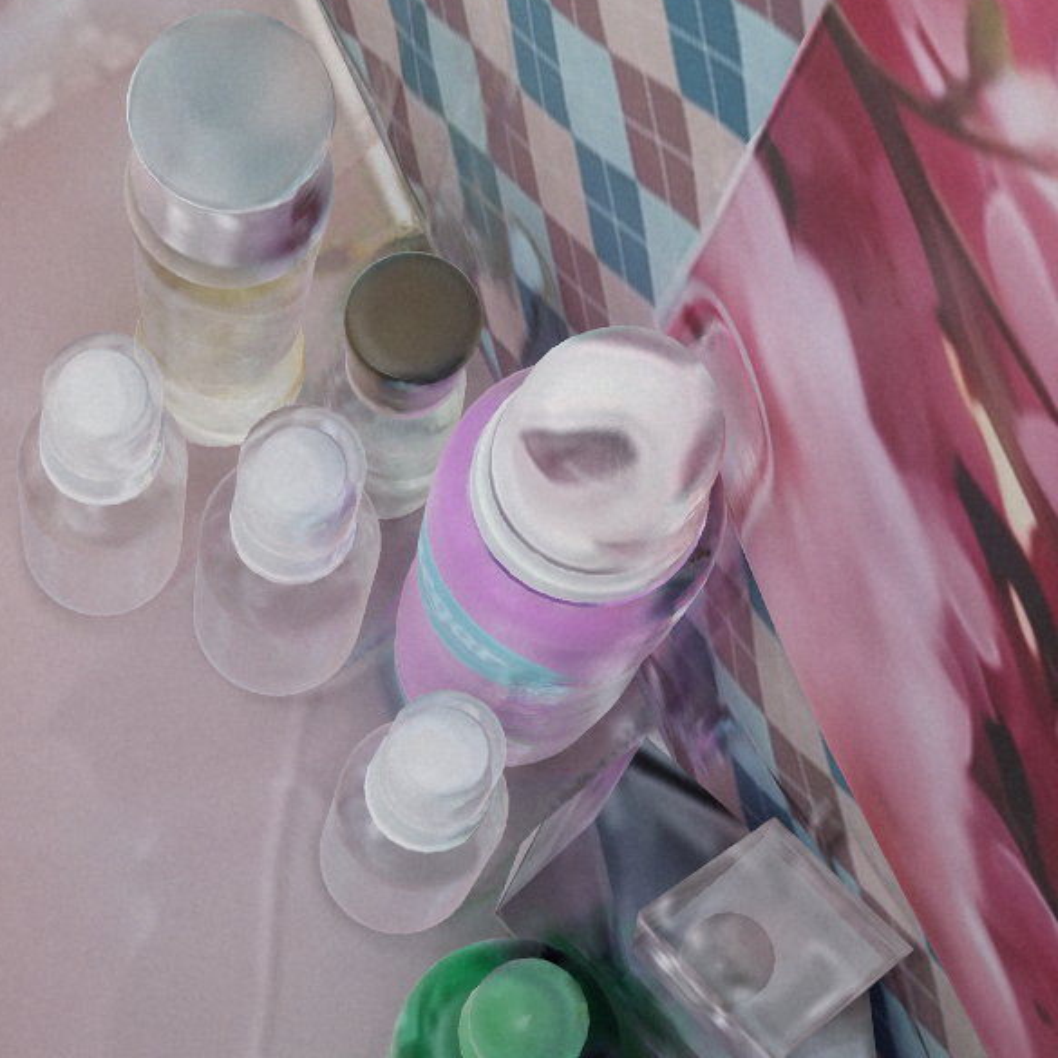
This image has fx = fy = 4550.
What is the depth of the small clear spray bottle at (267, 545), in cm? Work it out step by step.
True span: about 3.0 cm
Edge pixels: (198, 532), (377, 567)
Span in the image = sqrt((377 - 198)^2 + (567 - 532)^2) = 182 px
Depth = focal length * true span / span in the image = 4550 * 3.0 / 182 = 75.0 cm
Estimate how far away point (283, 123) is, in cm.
68.0
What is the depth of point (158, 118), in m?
0.680
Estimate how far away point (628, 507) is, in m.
0.641
